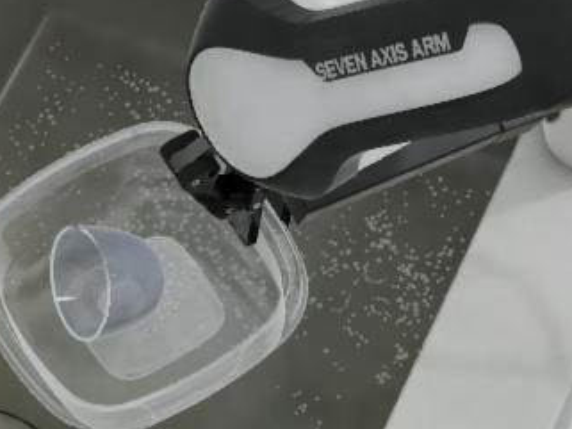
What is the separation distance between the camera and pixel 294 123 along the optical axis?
3.540ft

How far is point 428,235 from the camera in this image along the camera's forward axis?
1.700 m

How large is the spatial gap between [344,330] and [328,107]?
624 millimetres

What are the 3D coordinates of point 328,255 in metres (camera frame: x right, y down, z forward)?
(0.028, 0.027, 1.701)

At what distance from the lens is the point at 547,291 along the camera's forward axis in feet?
4.637

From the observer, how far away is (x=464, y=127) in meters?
1.011

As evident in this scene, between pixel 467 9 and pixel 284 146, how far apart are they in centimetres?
14.3

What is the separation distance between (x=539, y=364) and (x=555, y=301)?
0.128 feet

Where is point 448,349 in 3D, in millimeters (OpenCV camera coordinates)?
(88, 74, 1401)

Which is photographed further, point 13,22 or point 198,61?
point 13,22

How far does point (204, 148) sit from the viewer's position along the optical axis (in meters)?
1.324

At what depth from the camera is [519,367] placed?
1392mm

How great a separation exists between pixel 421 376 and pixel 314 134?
1.134 feet

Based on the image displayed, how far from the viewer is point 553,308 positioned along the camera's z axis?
1.408 meters

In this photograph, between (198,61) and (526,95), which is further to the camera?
(198,61)

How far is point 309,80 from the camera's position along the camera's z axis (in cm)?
106.2

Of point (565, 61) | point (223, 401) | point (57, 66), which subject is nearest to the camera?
point (565, 61)

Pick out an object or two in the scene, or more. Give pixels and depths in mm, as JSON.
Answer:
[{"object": "blue cup", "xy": [116, 259], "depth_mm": 1383}]
